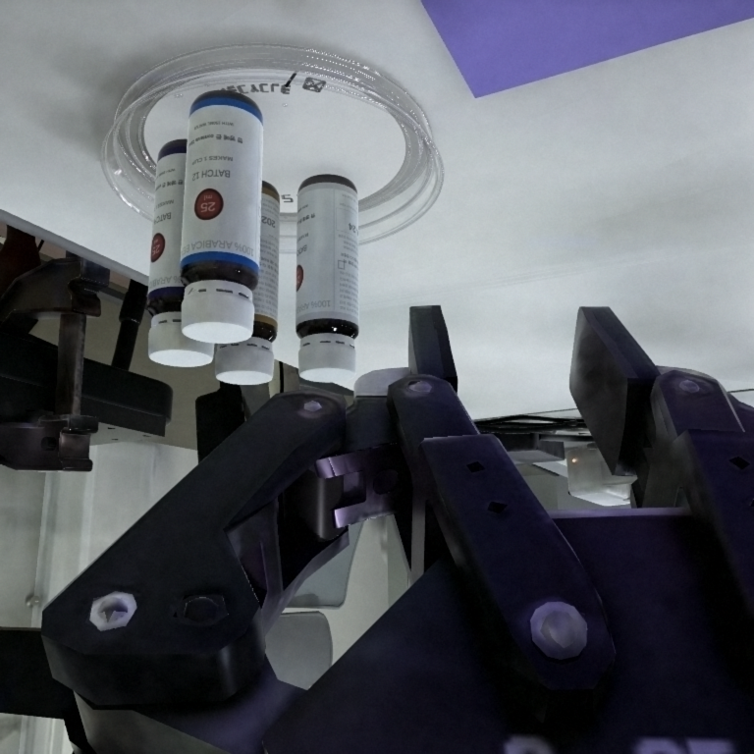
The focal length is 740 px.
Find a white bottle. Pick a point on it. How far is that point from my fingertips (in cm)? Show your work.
Where the fingertips would meet: at (502, 343), depth ≈ 17.1 cm
White bottle: at (224, 197), depth ≈ 22.4 cm
Ahead = object depth − fingertip depth = 22.4 − 17.1 = 5.3 cm
Right of the fingertips ≈ -7.5 cm
Down from the fingertips ≈ -4.7 cm
Straight-line distance = √(ahead² + right² + down²) = √(5.3² + (-7.5)² + (-4.7)²) = 10.3 cm
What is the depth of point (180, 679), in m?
0.078
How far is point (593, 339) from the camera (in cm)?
15.2
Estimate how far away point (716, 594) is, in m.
0.085
